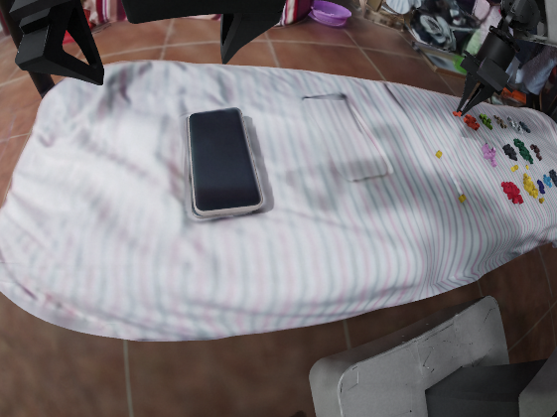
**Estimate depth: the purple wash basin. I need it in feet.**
4.9 feet

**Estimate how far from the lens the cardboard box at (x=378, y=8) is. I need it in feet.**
5.3 feet

